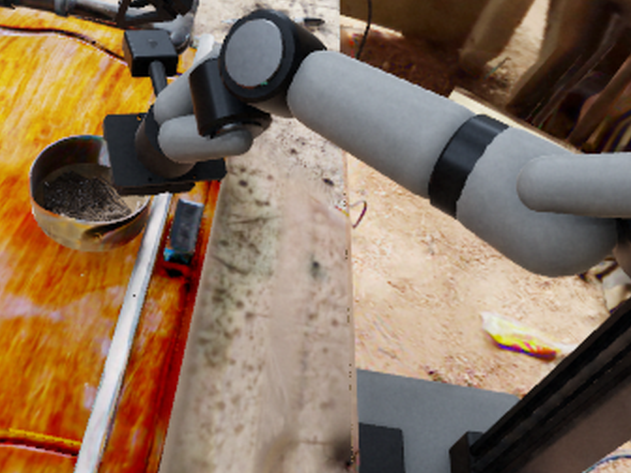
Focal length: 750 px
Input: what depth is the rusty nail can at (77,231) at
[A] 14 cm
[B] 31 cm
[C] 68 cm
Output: [C] 68 cm
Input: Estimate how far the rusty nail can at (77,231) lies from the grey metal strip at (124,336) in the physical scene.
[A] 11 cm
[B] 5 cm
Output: [A] 11 cm
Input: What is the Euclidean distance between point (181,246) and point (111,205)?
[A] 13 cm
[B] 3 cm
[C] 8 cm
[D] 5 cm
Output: [C] 8 cm
